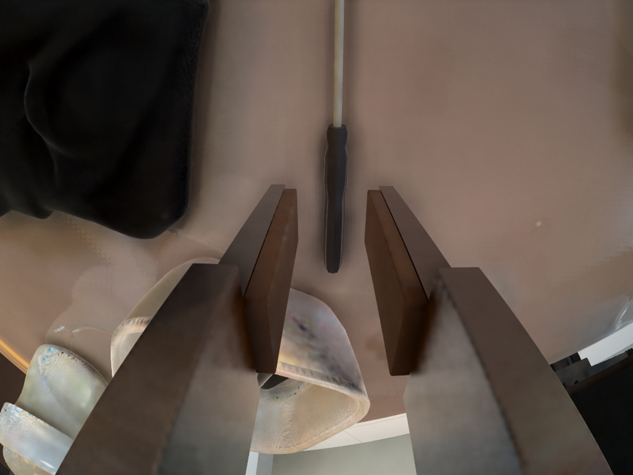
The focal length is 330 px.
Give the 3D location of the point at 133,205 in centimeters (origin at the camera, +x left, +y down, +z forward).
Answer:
(5.0, -0.9, 8.0)

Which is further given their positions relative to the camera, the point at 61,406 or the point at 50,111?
the point at 61,406

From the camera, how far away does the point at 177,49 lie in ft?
0.200

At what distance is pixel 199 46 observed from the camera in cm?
6.8

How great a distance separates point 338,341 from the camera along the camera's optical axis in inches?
4.06

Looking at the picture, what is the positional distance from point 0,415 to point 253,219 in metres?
0.228

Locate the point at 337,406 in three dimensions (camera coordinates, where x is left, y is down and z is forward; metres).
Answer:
(-0.008, 0.064, 0.113)

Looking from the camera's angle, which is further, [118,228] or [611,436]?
[611,436]

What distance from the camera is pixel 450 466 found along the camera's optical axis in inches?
1.02

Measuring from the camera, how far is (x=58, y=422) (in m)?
0.137

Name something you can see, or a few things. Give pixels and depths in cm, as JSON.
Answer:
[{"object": "small black screwdriver", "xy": [333, 249], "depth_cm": 10.2}]

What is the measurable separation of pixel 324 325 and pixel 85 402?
0.185m

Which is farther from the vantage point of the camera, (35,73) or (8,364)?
(8,364)

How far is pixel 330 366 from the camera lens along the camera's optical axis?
0.297ft

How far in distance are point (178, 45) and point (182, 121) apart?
0.020m

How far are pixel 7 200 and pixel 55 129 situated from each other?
56 millimetres

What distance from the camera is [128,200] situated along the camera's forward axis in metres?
0.078

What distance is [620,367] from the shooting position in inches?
10.54
